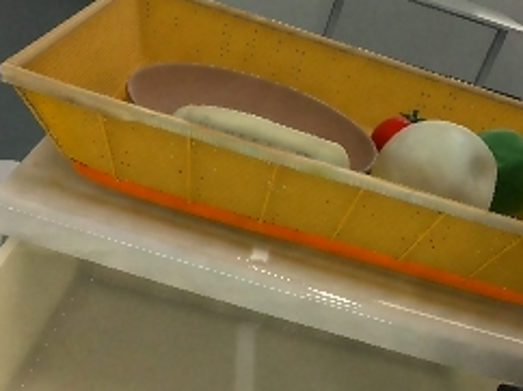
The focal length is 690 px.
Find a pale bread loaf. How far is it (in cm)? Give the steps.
Pixel: (258, 132)
Edges: (183, 107), (347, 156)
Size in pixels = sqrt((347 - 183)^2 + (156 - 107)^2) = 171 px
True size: about 9.7 cm
Depth = focal length * true size / size in pixels = 690 * 9.7 / 171 = 39.1 cm
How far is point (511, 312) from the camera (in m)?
0.460
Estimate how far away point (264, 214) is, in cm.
43.0
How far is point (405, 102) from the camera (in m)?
0.683
